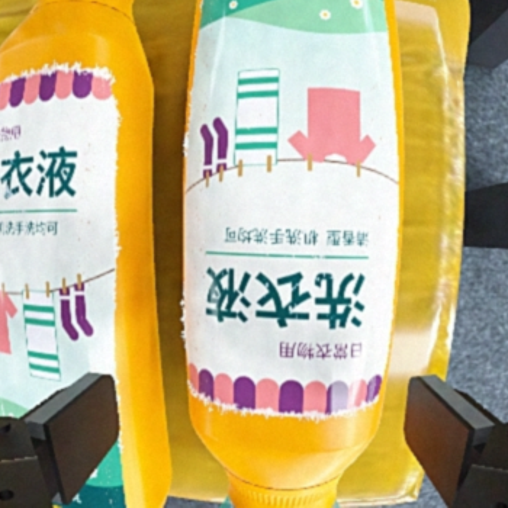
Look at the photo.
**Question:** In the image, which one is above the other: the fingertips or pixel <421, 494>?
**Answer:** the fingertips

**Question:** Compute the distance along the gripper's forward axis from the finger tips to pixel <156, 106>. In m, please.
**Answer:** 0.08 m

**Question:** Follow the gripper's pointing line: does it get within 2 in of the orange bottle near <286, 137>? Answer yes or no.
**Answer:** no

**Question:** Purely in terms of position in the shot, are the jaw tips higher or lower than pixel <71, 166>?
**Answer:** lower

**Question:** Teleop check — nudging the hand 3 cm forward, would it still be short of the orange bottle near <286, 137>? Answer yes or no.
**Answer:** no

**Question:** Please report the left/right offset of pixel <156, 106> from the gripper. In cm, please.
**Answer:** left: 6 cm

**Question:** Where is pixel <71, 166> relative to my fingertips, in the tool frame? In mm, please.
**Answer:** left: 67 mm, then up: 74 mm, then forward: 15 mm

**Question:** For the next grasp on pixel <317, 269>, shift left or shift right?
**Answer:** right

